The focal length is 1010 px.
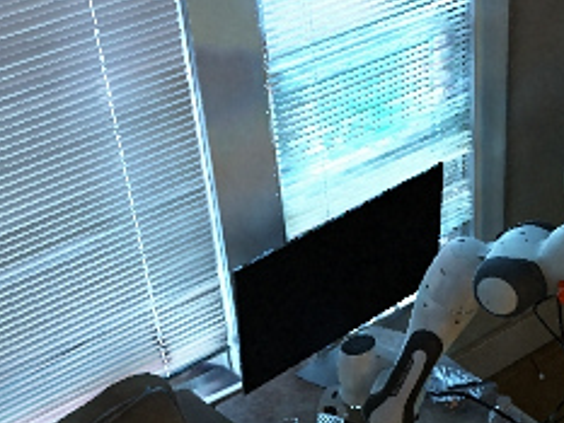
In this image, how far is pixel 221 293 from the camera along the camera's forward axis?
2.44 meters

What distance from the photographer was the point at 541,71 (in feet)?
8.99

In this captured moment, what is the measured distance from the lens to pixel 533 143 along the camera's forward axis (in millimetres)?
2846

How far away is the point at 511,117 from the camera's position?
2.75 metres

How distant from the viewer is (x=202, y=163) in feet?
7.33

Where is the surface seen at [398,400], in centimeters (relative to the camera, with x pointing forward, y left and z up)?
(185.8, -21.1, -34.4)

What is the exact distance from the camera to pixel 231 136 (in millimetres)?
2202

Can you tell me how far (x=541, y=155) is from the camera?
2.89 metres

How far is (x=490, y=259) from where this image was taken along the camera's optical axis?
1.66 meters

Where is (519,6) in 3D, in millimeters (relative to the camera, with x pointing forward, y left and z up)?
(2591, -607, 528)
